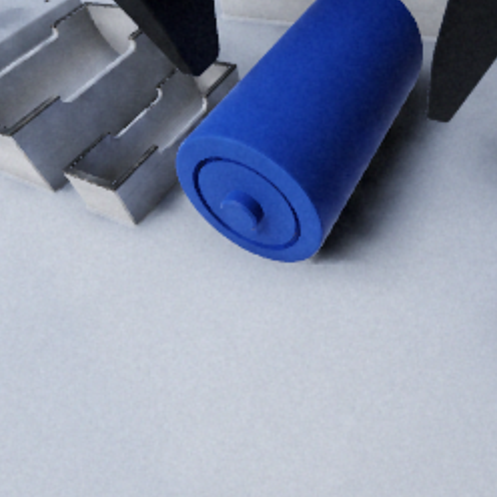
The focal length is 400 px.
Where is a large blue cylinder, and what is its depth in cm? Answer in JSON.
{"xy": [267, 169], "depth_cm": 6.5}
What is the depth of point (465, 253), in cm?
8.3
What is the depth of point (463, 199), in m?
0.09
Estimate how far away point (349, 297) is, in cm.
8.2
